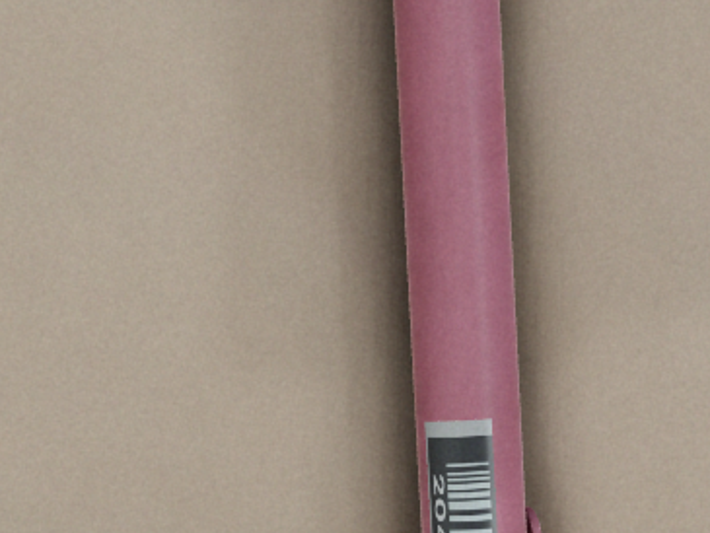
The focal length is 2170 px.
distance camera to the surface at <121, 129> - 211 millimetres
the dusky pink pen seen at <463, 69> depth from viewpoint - 199 millimetres
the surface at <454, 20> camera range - 199 millimetres
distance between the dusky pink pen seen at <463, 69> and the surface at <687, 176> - 26 millimetres
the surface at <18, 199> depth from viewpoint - 212 millimetres
